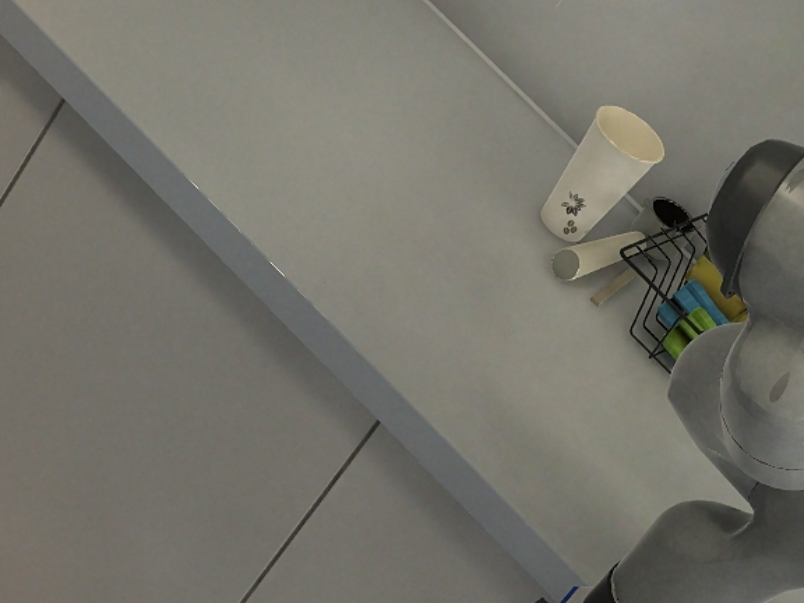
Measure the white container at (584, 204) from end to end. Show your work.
Actual span: about 14.9 cm
Edges: (543, 219), (643, 121)
Span in the image = sqrt((643 - 543)^2 + (219 - 121)^2) = 140 px
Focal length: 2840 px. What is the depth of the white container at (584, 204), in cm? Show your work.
Depth = focal length * actual span / span in the image = 2840 * 14.9 / 140 = 302.3 cm
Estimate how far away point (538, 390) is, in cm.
278.3
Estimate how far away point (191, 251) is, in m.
2.775
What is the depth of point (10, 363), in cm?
293.0
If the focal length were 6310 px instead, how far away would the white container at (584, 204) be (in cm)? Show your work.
Depth = focal length * actual span / span in the image = 6310 * 14.9 / 140 = 671.6 cm
